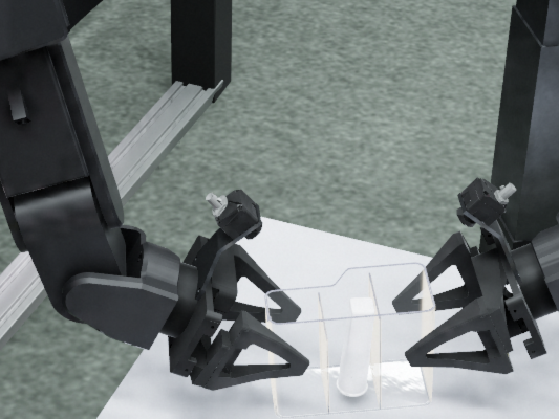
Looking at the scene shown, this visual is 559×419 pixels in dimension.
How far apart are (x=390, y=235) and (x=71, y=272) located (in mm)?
1382

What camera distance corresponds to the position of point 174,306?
1242mm

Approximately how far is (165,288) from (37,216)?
110mm

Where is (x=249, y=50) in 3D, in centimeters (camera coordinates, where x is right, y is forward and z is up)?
(-5.4, 300.4, 28.4)

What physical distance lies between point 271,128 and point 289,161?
10.2cm

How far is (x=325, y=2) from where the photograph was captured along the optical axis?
315.4 cm

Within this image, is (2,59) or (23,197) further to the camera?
(23,197)

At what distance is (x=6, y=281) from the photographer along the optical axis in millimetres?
2418

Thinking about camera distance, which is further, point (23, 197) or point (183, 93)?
point (183, 93)

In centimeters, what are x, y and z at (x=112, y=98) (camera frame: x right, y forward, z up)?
(-28.4, 286.3, 18.9)

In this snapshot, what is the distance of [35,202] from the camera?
1.205m

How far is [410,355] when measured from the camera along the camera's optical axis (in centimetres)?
129.5

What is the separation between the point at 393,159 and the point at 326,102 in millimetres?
200

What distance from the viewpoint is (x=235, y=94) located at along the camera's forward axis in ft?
9.463

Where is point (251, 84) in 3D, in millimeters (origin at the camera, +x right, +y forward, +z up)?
(-49, 2913, 217)

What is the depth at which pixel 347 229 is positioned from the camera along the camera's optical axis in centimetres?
258.0

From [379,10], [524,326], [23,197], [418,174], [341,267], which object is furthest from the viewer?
[379,10]

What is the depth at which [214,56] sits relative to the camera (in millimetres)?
2804

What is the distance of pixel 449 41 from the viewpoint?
305.0 cm

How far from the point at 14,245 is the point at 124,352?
301 mm

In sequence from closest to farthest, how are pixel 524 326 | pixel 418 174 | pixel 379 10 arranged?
pixel 524 326
pixel 418 174
pixel 379 10

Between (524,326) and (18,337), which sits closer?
(524,326)

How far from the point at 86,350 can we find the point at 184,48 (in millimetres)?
677
